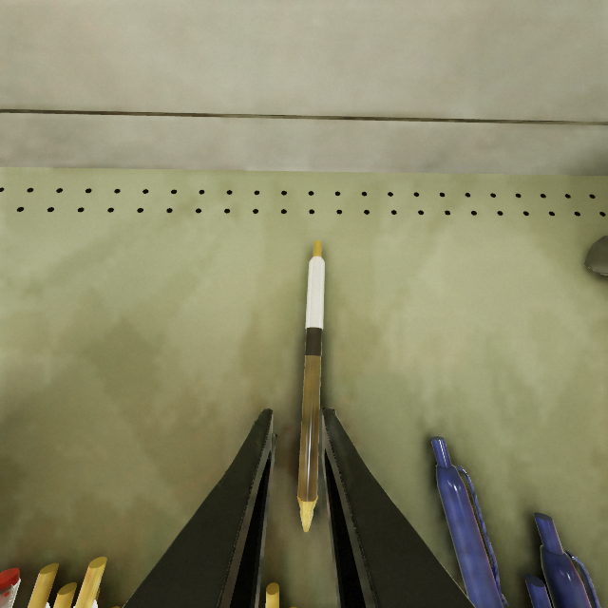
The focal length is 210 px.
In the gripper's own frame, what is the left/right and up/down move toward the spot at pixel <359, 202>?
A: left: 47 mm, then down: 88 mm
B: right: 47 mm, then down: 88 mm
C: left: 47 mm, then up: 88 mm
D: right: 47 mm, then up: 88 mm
D
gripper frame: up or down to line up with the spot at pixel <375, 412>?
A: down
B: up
A
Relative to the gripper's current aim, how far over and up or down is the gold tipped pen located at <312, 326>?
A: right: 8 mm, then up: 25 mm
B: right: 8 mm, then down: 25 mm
A
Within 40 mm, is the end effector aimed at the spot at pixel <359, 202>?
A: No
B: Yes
A
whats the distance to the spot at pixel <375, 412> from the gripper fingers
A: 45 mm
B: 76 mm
A
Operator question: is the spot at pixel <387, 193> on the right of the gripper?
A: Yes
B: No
A
